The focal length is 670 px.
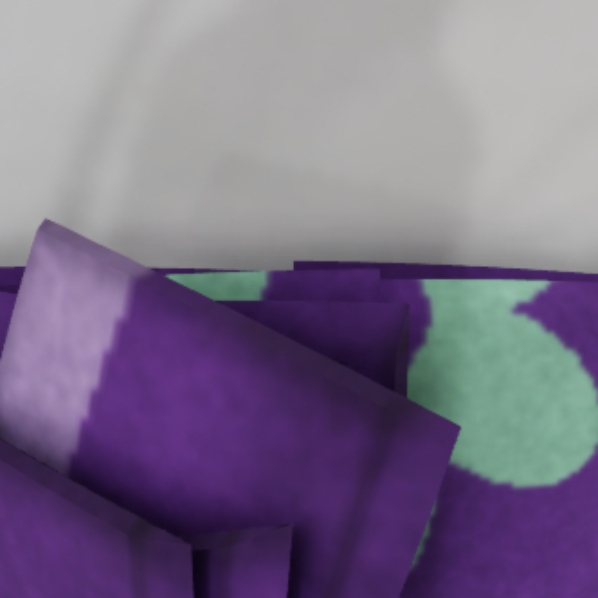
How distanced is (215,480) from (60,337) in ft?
0.086

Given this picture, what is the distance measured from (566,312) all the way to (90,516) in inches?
3.32

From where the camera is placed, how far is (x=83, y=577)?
6.6cm

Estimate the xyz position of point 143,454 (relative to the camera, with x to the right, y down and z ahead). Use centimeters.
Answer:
(-1.8, 1.7, 7.3)

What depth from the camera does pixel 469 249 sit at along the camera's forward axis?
0.404ft

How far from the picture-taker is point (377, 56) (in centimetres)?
12.2

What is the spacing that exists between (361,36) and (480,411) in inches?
2.86

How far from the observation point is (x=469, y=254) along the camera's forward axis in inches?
4.85

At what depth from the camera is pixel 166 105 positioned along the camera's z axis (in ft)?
0.393

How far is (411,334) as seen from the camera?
10.8 cm

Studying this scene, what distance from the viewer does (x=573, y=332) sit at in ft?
0.361

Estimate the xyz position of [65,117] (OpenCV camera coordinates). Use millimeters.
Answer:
(-43, -35, 119)

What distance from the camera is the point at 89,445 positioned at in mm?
76

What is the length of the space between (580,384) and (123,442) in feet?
0.259

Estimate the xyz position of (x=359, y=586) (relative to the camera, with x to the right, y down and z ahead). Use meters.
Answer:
(0.006, 0.029, 0.063)

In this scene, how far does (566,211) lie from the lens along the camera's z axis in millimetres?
124

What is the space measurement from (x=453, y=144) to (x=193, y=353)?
0.075 m

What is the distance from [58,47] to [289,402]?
92 mm
